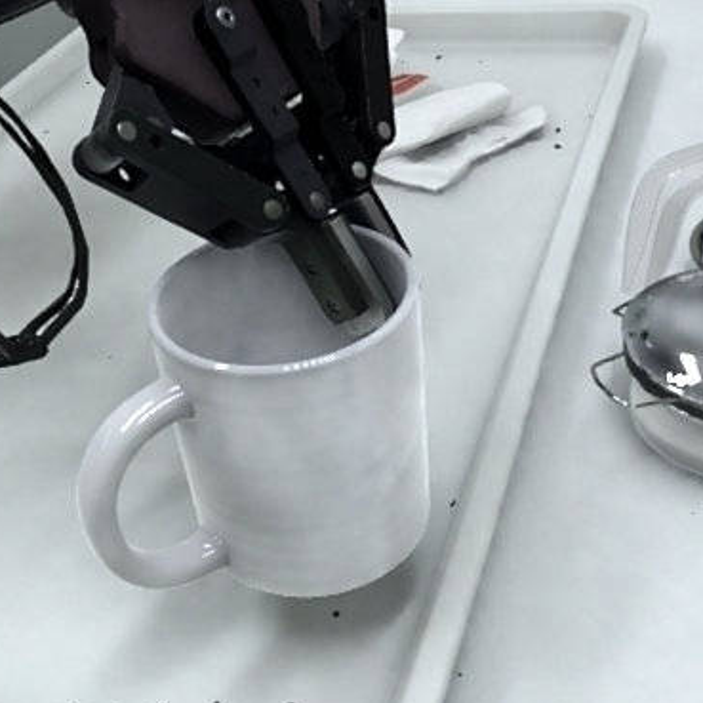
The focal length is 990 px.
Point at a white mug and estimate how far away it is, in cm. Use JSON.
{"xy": [294, 385], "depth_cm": 26.7}
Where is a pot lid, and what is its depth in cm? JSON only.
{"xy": [686, 328], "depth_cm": 38.6}
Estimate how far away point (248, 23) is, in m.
0.29
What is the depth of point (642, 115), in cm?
63.5
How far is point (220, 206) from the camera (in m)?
0.28
